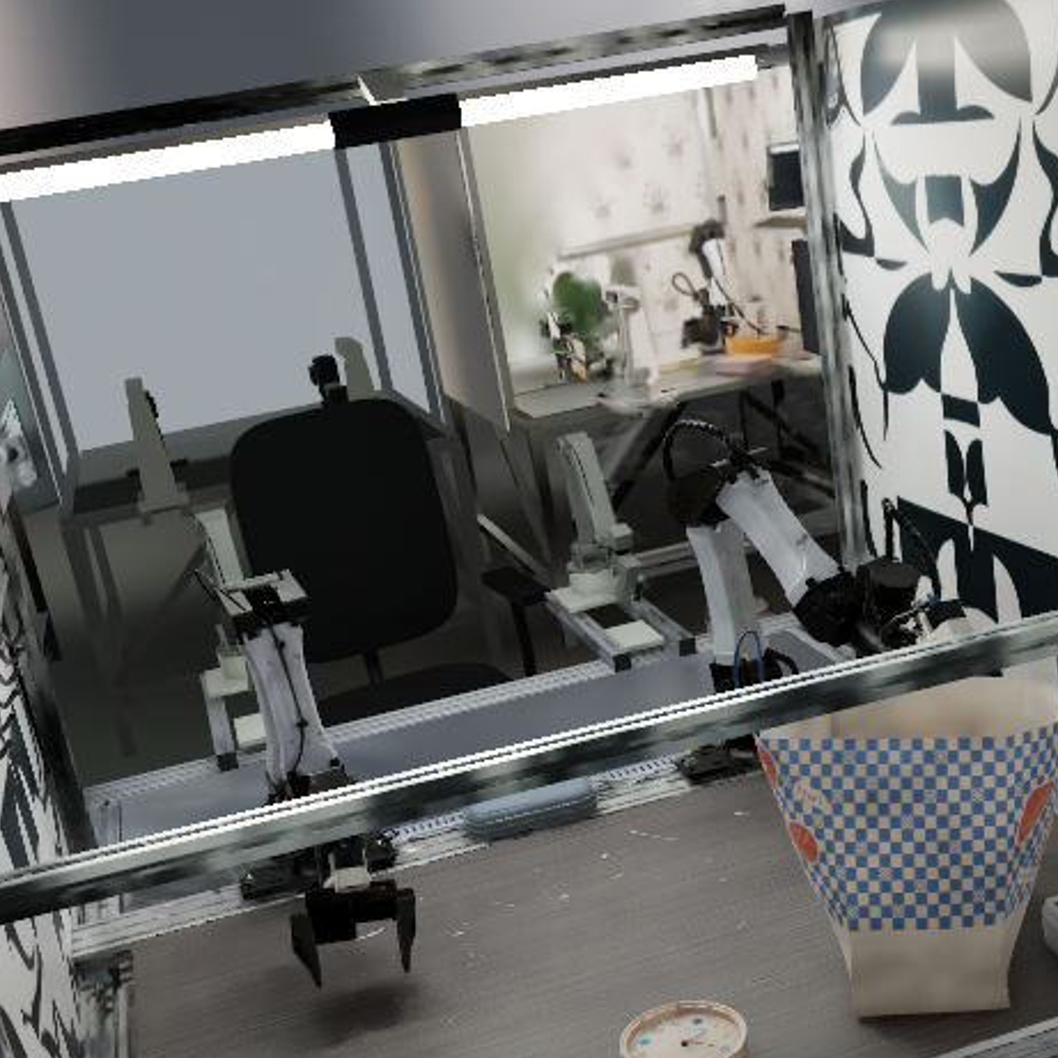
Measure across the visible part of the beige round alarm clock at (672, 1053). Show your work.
Physical span ~ 12.5 cm
Endpoints: (619, 1053), (750, 1053)
Apparent span = 750 - 619 = 131 px
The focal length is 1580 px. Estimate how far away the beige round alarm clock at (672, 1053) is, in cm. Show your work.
Distance = focal length * physical span / apparent span = 1580 * 12.5 / 131 = 150.8 cm
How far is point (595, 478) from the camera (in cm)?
277.4
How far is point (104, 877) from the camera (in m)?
1.19
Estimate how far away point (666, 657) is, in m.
2.67
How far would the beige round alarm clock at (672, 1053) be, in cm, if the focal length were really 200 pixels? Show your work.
Distance = focal length * physical span / apparent span = 200 * 12.5 / 131 = 19.1 cm
